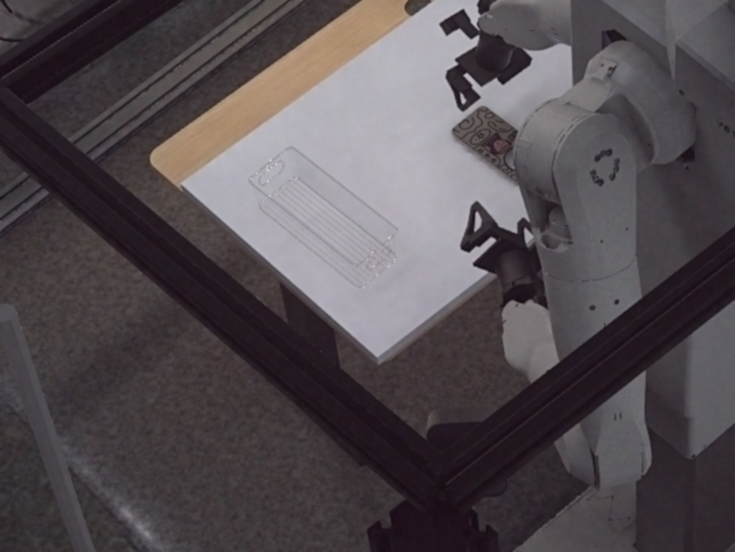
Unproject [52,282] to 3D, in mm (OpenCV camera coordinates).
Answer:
(-603, 12, 4624)

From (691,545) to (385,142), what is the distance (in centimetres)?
84.1

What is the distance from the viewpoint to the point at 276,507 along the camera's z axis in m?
4.290

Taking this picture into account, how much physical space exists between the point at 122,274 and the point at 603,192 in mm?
1956

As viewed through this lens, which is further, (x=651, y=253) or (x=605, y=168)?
(x=651, y=253)

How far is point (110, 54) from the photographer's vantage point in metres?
4.948

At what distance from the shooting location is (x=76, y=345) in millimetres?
4533

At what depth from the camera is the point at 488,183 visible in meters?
3.942

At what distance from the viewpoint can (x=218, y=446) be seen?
14.352ft

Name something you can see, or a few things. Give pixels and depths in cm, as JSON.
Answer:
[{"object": "clear plastic bin", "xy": [348, 243], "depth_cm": 389.6}, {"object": "rounded rectangular slab", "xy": [484, 138], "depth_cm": 398.3}]

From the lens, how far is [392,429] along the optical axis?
204.6cm

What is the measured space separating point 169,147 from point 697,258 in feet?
6.765

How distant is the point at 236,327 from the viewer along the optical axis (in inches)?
83.50

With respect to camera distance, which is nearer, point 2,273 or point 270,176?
point 270,176

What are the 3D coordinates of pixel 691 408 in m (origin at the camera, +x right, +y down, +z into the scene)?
(0.451, 0.184, 3.354)

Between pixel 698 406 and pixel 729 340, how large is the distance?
0.118m

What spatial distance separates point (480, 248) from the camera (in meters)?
3.867

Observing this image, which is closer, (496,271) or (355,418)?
(355,418)
